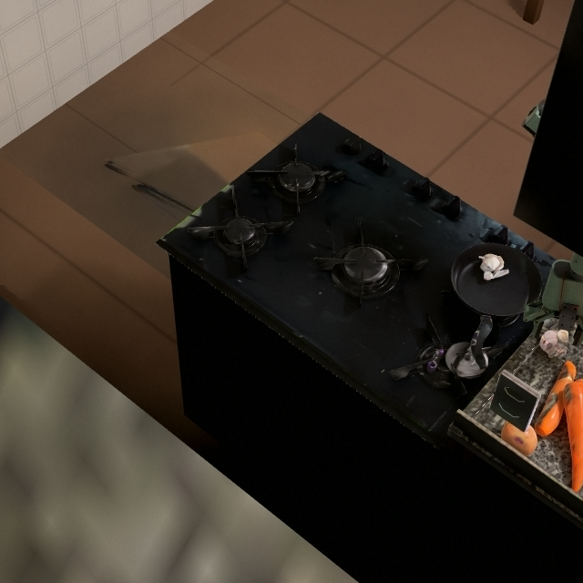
- Guess how far pixel (465,127) is from the lens. In m, please. A rough figure will do.
- 3.7 m.
- What depth does the camera see the orange carrot at (547,424) at? In m, please. A rough figure will do.
- 2.0 m.
- Which is nearer to us in this shot, pixel (332,327) or pixel (297,531)?
- Pixel (332,327).
- How much distance separates the camera from the pan support at (401,374)? In m, please. A rough figure will do.
- 2.1 m.
- Guess how far pixel (342,220) is from the lens. In m, please. A rough figure will do.
- 2.4 m.
- How far is it from the pan support at (401,374) over to the orange carrot at (547,424)? In m, please. A rough figure will do.
- 0.3 m.
- What is the distance between the camera and pixel (175,346)? In m, please. A rough figure will do.
- 3.1 m.
- please estimate depth for pixel (500,477)
In m, please. A rough figure will do.
- 2.1 m.
